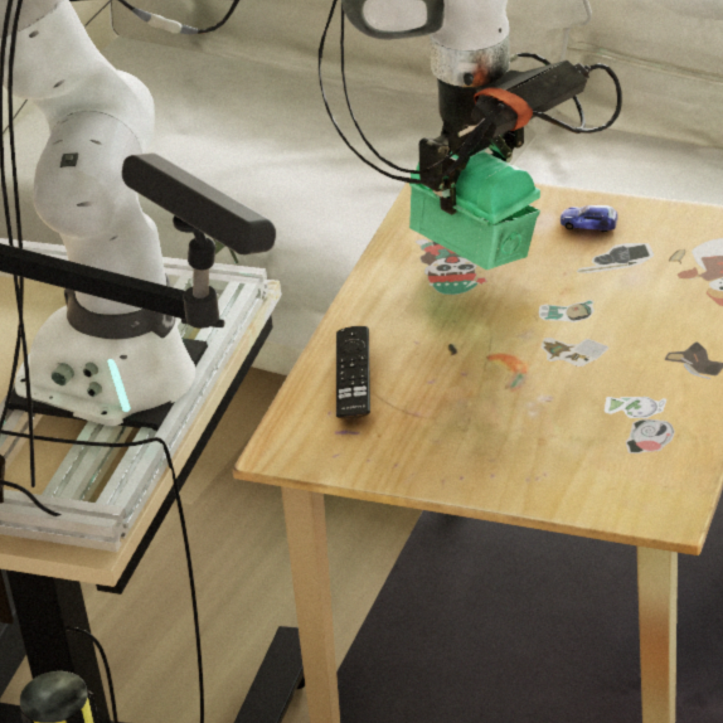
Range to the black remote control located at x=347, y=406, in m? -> ~2.5 meters.
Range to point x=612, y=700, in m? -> ~2.8 meters.
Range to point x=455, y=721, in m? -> ~2.8 meters.
